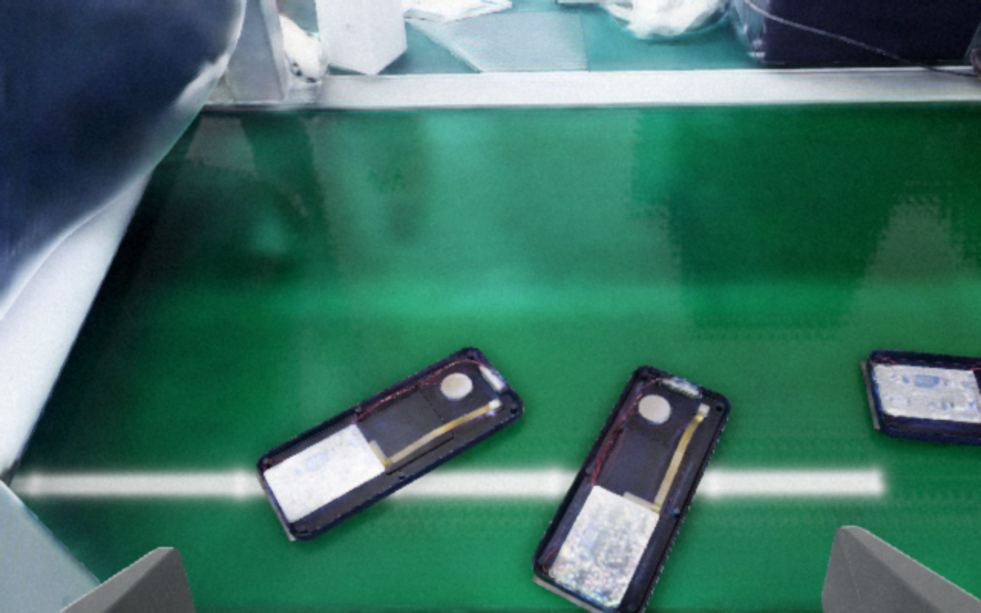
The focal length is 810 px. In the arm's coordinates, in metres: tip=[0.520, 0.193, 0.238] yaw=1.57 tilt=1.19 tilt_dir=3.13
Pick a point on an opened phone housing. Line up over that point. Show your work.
Opened phone housing: at (673, 425)
Going straight down, the gripper lands: below the picture
Gap right in the picture ≈ 0.088 m
Gap up in the picture ≈ 0.192 m
Picture right, in the arm's axes = (cos(yaw), sin(yaw)) = (cos(1.57), sin(1.57)) = (0.001, 1.000)
Picture up, in the arm's axes = (-sin(yaw), cos(yaw)) = (-1.000, 0.001)
Move = gap right * picture right + gap up * picture up = 0.088 * (0.001, 1.000) + 0.192 * (-1.000, 0.001) = (-0.192, 0.088) m
Goal = tip + move = (0.520, 0.193) + (-0.192, 0.088) = (0.328, 0.281) m
Distance to move = sqrt((-0.192)^2 + 0.088^2) = 0.211 m
Already lined up (within 0.02 m)? 0.211 >= 0.02, so no
